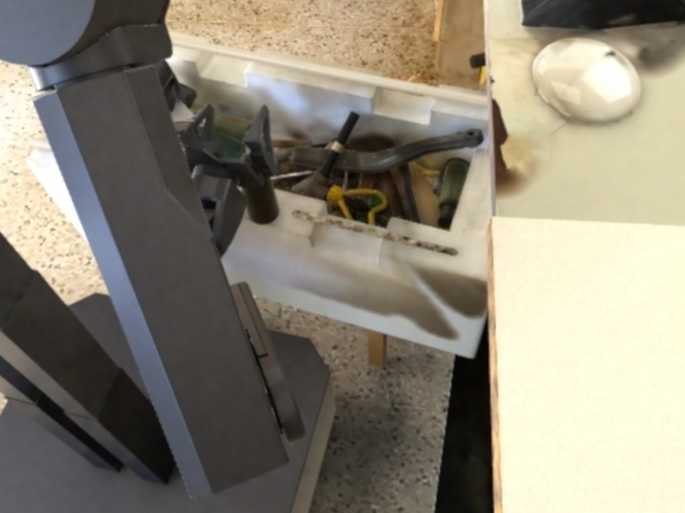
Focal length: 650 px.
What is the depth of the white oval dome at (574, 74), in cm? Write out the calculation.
Real size ≈ 12.4 cm
Opposite edges: (537, 56), (634, 105)
Apparent size = √((634 − 537)² + (105 − 56)²) = 109 px
Distance = focal length × real size / apparent size = 650 × 12.4 / 109 = 73.9 cm
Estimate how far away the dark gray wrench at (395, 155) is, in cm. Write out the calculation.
Real size ≈ 25.8 cm
Opposite edges: (334, 165), (483, 141)
Apparent size = √((483 − 334)² + (165 − 141)²) = 151 px
Distance = focal length × real size / apparent size = 650 × 25.8 / 151 = 111.1 cm
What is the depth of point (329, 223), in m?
0.947
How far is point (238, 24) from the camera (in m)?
2.259
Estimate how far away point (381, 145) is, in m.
1.179
